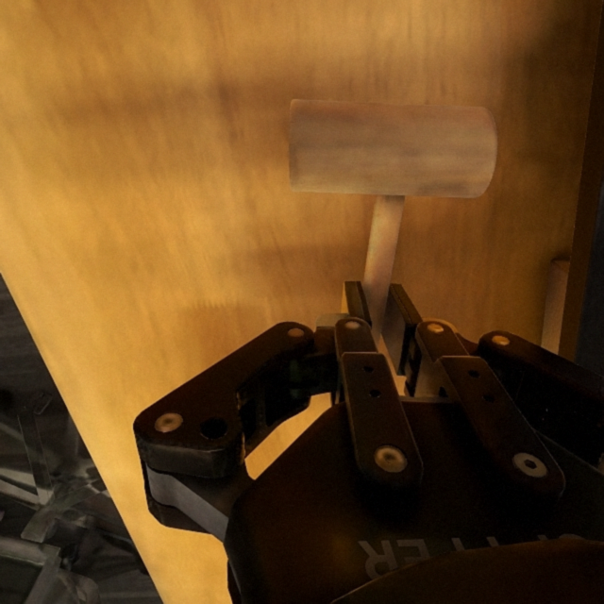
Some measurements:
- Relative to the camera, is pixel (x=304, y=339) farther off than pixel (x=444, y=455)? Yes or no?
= Yes
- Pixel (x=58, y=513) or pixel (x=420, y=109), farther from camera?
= pixel (x=58, y=513)
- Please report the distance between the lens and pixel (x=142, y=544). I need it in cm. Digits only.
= 32.2
